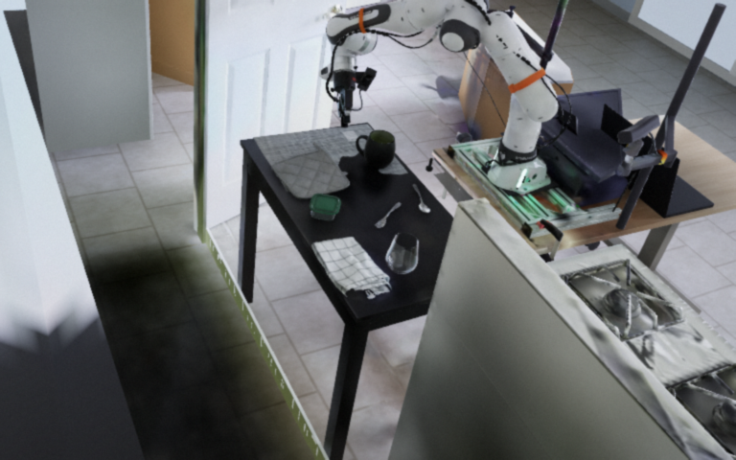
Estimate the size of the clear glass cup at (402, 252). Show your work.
Physical span: about 11.7 cm
Edges: (401, 274), (403, 232)
Apparent span = sqrt((403 - 401)^2 + (274 - 232)^2) = 42 px
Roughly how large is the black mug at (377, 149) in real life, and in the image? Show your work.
Physical span: about 13.1 cm
Edges: (371, 132), (384, 168)
Apparent span = sqrt((384 - 371)^2 + (168 - 132)^2) = 38 px
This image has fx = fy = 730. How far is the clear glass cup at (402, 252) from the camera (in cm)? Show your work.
Distance from the camera = focal length * physical span / apparent span = 730 * 11.7 / 42 = 203.4 cm
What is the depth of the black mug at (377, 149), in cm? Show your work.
Distance from the camera = focal length * physical span / apparent span = 730 * 13.1 / 38 = 251.7 cm
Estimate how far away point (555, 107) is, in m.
2.203
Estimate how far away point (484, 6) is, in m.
2.174
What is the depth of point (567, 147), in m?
2.521
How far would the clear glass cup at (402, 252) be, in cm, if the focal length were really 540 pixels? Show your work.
Distance from the camera = focal length * physical span / apparent span = 540 * 11.7 / 42 = 150.4 cm
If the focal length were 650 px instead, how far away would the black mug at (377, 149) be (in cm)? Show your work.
Distance from the camera = focal length * physical span / apparent span = 650 * 13.1 / 38 = 224.1 cm
